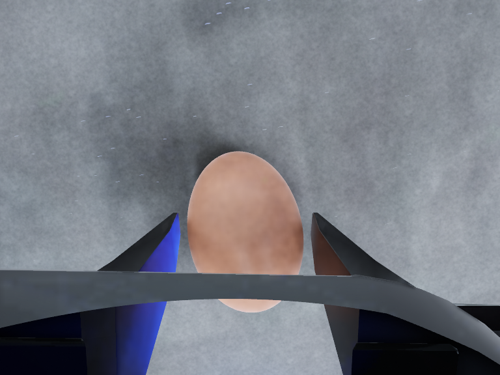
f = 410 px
<question>Tell me the horizontal and vertical moves to align the end effector with the point at column 343, row 185.
(A) 4.2 cm to the left, then 0.5 cm up
(B) 4.2 cm to the right, then 0.5 cm up</question>
<answer>B</answer>
<question>Estimate how far from the lens the point at column 449, row 222 is.
(A) 11.3 cm
(B) 17.5 cm</question>
<answer>B</answer>
<question>which way to nudge the arm for the point at column 484, row 137, left or right
(A) left
(B) right</question>
<answer>B</answer>
<question>What's the lateral misalignment of the point at column 449, row 222 relative to the jaws?
(A) 8.8 cm to the left
(B) 8.8 cm to the right</question>
<answer>B</answer>
<question>If the gripper moves 5 cm in the direction it points, is it still short of the point at column 484, row 137, or not?
(A) Yes
(B) No</question>
<answer>B</answer>
